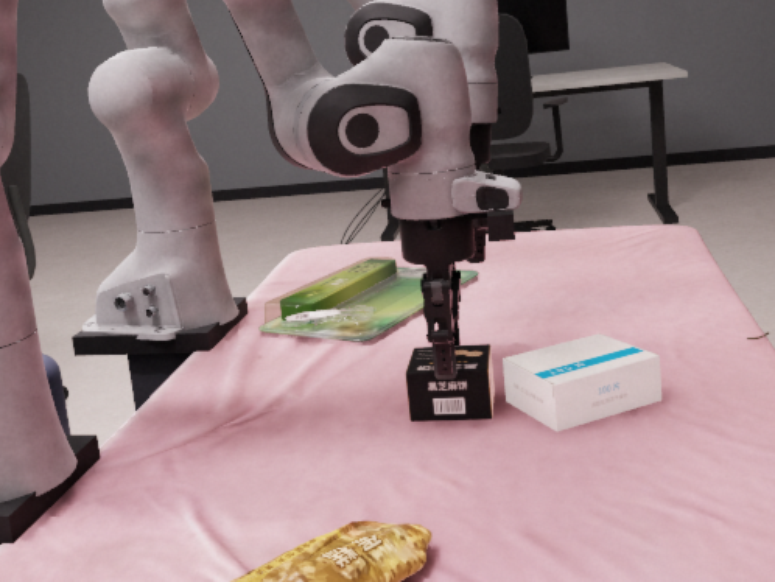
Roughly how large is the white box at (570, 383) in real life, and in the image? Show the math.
Physical span ≈ 15.7 cm
Endpoints: (505, 401), (659, 361)
Span in pixels = sqrt((659 - 505)^2 + (401 - 361)^2) = 159 px
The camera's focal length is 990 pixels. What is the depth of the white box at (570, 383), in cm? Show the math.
Distance = focal length * physical span / span in pixels = 990 * 15.7 / 159 = 97.8 cm
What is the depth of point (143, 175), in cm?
133.6
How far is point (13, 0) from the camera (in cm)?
87.5
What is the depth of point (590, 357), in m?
1.007
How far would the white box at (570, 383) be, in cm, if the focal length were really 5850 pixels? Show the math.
Distance = focal length * physical span / span in pixels = 5850 * 15.7 / 159 = 577.6 cm
